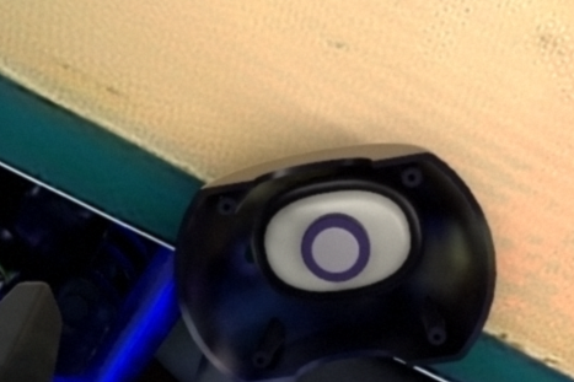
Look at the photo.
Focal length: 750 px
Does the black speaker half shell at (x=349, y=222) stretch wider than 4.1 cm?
Yes.

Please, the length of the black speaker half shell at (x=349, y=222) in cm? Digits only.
8.6

